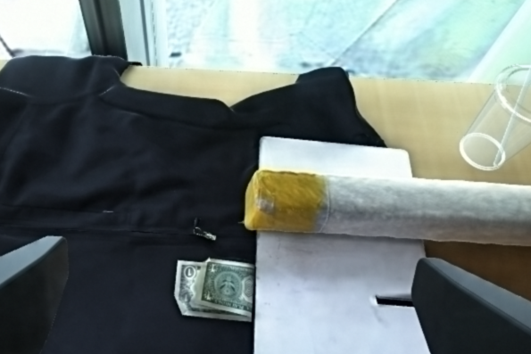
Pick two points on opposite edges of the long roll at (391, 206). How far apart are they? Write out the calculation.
True size ≈ 7.0 cm
Opposite edges: (390, 237), (393, 177)
Apparent size = √((393 - 390)² + (237 - 177)²) = 60 px
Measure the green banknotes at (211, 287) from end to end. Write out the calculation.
True size ≈ 8.7 cm
Opposite edges: (175, 284), (253, 292)
Apparent size = √((253 - 175)² + (292 - 284)²) = 78 px
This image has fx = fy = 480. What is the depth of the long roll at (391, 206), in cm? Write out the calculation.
Distance from the camera = focal length × true size / apparent size = 480 × 7.0 / 60 = 56.0 cm
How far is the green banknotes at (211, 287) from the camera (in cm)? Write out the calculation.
Distance from the camera = focal length × true size / apparent size = 480 × 8.7 / 78 = 53.5 cm
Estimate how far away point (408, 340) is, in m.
0.513
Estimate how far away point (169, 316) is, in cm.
52.2
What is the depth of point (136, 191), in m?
0.602
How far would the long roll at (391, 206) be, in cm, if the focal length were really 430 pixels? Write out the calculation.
Distance from the camera = focal length × true size / apparent size = 430 × 7.0 / 60 = 50.2 cm
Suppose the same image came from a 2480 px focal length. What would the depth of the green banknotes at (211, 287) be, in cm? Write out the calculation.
Distance from the camera = focal length × true size / apparent size = 2480 × 8.7 / 78 = 276.6 cm
